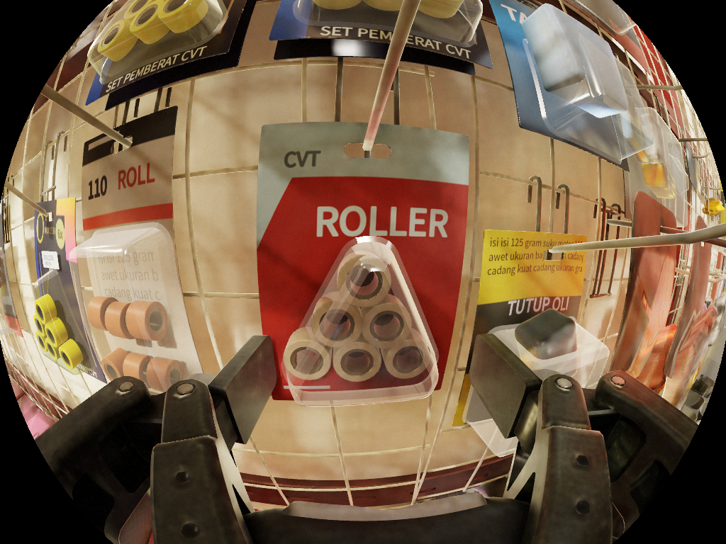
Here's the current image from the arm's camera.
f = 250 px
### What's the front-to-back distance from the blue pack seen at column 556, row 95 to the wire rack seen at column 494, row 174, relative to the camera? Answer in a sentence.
The additional distance from the camera to the wire rack seen at column 494, row 174, beyond the blue pack seen at column 556, row 95, is 1.3 inches.

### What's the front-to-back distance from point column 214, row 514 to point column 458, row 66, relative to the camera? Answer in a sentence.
The additional distance from the camera to point column 458, row 66, beyond point column 214, row 514, is 2.4 inches.

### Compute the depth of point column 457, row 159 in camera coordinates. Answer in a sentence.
In camera coordinates, point column 457, row 159 has a depth of 3.4 inches.

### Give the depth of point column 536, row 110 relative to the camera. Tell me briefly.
The scene depth at point column 536, row 110 is 2.7 inches.

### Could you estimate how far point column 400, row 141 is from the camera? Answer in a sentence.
From the viewpoint of this photo, point column 400, row 141 is 3.3 inches away.

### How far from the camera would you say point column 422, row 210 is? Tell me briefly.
The scene depth at point column 422, row 210 is 3.5 inches.

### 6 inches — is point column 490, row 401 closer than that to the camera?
Yes

